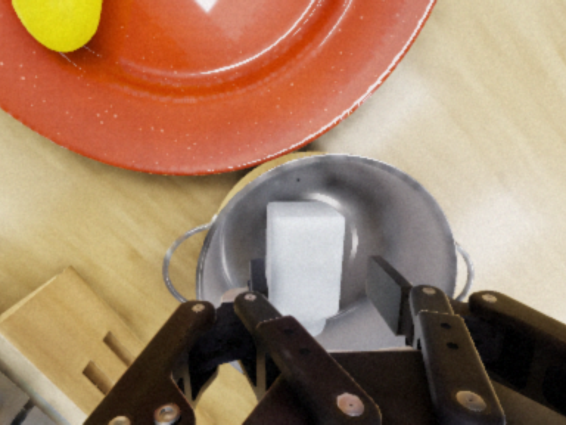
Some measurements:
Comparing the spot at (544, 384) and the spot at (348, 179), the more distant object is the spot at (348, 179).
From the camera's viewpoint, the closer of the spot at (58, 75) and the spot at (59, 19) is the spot at (59, 19).
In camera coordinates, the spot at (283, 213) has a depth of 17 cm.
